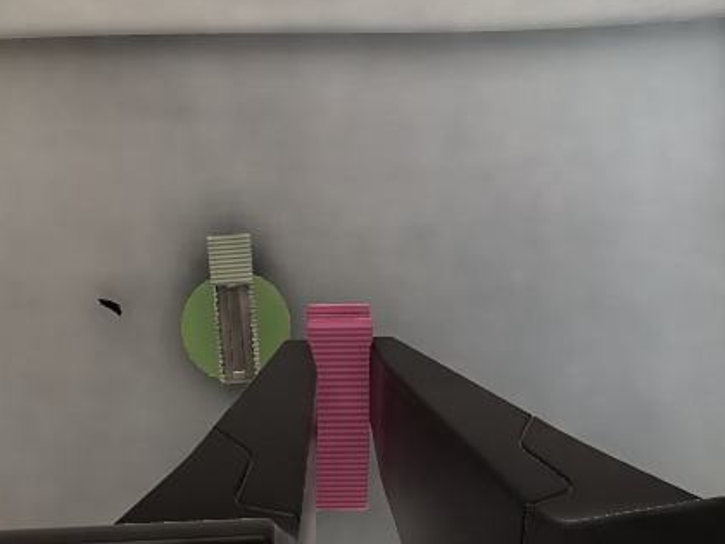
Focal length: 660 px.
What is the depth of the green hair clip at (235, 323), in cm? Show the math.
Actual size ≈ 3.4 cm
Edges: (235, 233), (235, 383)
Size in the image = 383 - 233 = 150 px
Distance from the camera = focal length · actual size / size in the image = 660 · 3.4 / 150 = 15.0 cm
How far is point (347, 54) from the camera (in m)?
0.165
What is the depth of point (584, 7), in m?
0.145
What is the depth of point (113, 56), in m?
0.164
